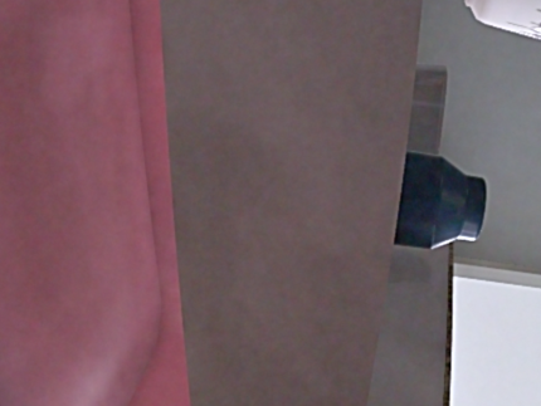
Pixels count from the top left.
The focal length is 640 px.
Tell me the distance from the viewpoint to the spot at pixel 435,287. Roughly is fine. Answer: 98 cm
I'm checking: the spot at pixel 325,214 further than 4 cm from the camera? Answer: yes
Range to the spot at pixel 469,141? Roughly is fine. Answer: 148 cm
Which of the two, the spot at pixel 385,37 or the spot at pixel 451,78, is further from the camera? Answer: the spot at pixel 451,78
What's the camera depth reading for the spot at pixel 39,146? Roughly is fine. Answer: 22 cm
